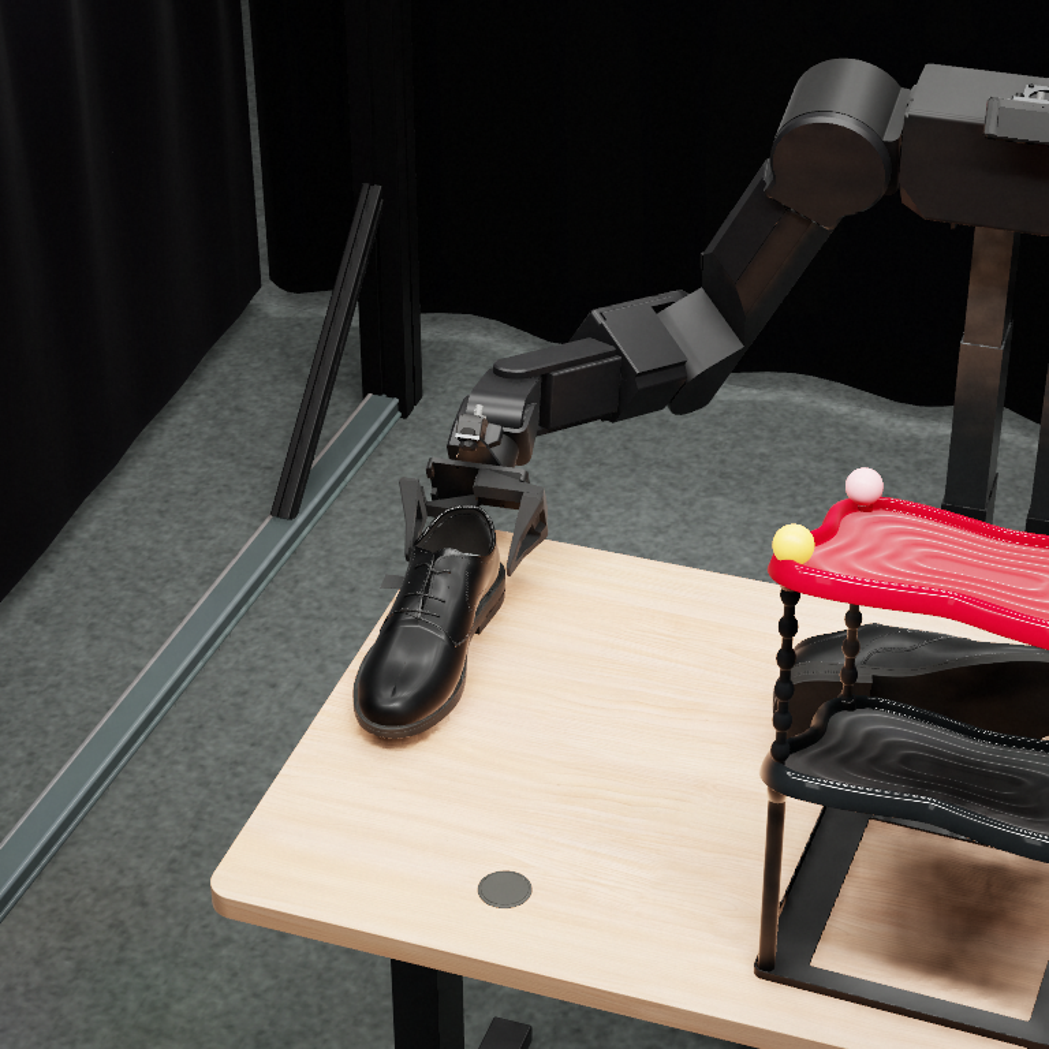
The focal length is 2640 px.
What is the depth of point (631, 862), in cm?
230.5
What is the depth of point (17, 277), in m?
3.583
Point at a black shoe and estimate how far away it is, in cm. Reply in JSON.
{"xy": [459, 547], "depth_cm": 262.7}
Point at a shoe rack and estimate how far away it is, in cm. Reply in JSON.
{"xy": [1000, 773], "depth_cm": 217.7}
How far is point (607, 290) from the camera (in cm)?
423.5
